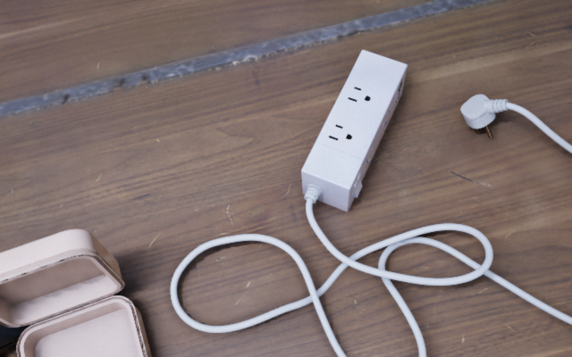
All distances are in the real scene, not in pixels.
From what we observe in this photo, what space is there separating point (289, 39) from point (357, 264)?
269 mm

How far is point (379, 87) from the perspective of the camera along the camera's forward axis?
0.571 m

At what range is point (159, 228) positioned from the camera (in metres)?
0.576

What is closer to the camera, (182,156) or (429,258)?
(429,258)

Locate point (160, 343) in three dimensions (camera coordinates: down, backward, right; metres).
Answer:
(0.139, -0.530, -0.106)

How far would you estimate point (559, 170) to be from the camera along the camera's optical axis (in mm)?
580

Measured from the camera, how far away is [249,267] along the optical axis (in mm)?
555

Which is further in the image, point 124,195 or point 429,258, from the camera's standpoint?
point 124,195

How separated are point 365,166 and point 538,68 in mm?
215

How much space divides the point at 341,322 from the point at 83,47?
39.9 cm

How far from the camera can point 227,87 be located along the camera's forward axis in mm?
640

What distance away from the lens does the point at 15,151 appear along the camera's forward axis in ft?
2.037

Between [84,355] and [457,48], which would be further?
[457,48]

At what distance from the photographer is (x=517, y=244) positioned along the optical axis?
0.551 m

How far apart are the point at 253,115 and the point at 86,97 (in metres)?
0.175

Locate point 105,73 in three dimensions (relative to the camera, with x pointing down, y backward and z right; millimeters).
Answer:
(-110, -657, -189)

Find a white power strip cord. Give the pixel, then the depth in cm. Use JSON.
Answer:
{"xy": [399, 239], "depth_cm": 54.1}

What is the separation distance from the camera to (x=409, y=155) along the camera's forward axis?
0.595 m
